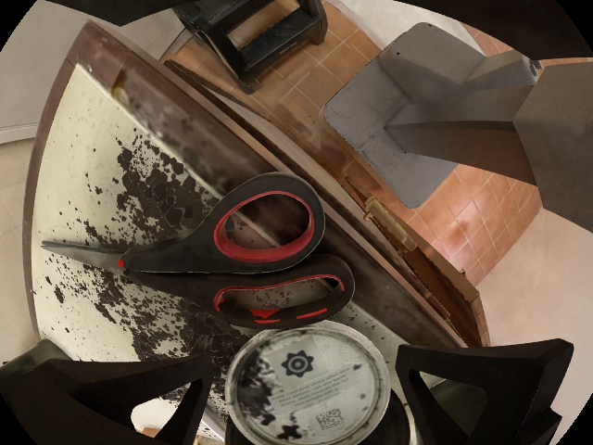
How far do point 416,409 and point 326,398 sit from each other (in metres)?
0.055

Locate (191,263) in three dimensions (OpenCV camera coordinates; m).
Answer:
(-0.047, 0.018, 0.097)

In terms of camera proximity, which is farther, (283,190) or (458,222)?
(458,222)

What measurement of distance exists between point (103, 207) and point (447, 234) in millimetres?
1376

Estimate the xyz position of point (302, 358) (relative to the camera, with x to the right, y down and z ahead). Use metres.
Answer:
(0.003, 0.073, 0.112)

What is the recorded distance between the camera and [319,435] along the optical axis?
0.097 metres

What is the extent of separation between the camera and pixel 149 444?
19 mm

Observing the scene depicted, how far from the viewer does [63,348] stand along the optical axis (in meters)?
0.161

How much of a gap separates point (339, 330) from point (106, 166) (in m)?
0.149

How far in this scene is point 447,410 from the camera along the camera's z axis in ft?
0.406

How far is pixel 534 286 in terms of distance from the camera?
33.33 inches

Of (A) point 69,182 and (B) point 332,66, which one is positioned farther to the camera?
(B) point 332,66

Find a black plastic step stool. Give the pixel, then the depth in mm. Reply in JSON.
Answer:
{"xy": [247, 61], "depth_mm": 661}

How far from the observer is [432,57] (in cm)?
46.7

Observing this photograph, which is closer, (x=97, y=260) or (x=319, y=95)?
(x=97, y=260)

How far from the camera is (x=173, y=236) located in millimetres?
105

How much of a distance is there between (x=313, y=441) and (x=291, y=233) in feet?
0.410

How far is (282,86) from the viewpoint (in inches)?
34.36
